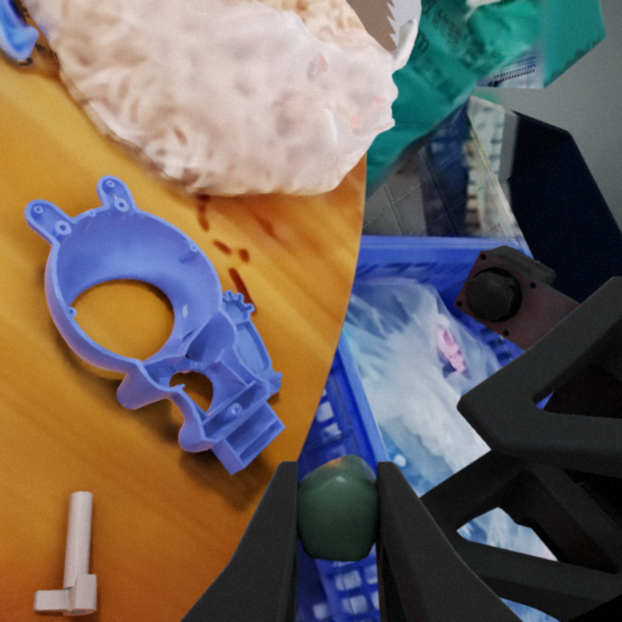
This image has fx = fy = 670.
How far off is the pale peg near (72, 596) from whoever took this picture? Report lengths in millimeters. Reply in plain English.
Seen from the camera, the pale peg near (72, 596) lies at a depth of 183 mm.
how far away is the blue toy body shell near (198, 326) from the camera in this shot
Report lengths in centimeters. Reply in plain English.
Looking through the camera, the blue toy body shell near (198, 326) is about 24.2 cm away.
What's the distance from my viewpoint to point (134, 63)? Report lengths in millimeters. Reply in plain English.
The distance from the camera to point (134, 63) is 256 mm.
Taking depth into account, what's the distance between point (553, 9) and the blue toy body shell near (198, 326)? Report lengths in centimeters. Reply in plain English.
Between point (553, 9) and the blue toy body shell near (198, 326), the distance is 93.8 cm.
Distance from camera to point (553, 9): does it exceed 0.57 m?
Yep
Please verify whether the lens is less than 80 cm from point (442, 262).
Nope
